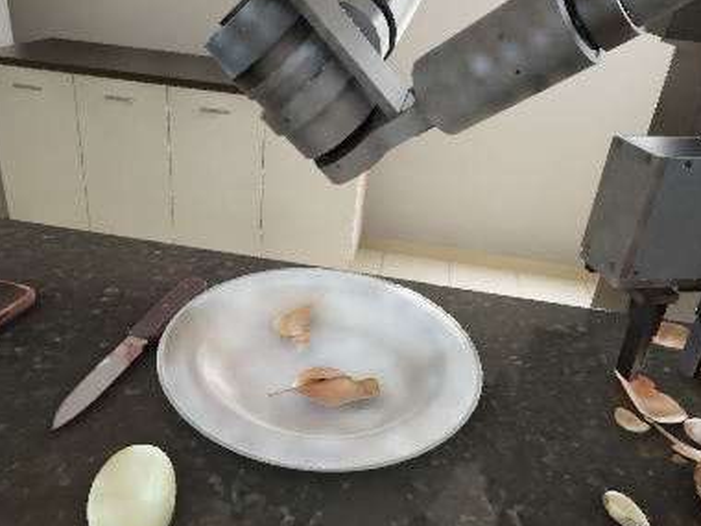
Query: Figure out whether the peeled white onion located at <137, 510> or the onion skin located at <665, 408> is nearer the camera.
Result: peeled white onion
Query: How much more distant from the viewpoint is the point at <648, 253> than the point at <163, 515> in centimetres? Digits only.
Result: 5.3
Query: Where along the depth axis is the point at <355, 502>, counting from the camera in centimetres? Digits only.
Result: 33.7
Query: What distance separates the point at <583, 8> from the camera in centimetres? Digits only.
Result: 31.5
Query: Depth ordering question: the point at <493, 523> in front of the point at <187, 353> relative to the camera?
Result: Yes.
Query: what is distance between the onion skin located at <665, 408> and the peeled white onion located at <137, 510>
Give it in centimetres. Digits only.
Result: 36.3
Query: From this vantage point, how far off is the point at <296, 491> in centimetres? Digits only.
Result: 34.0
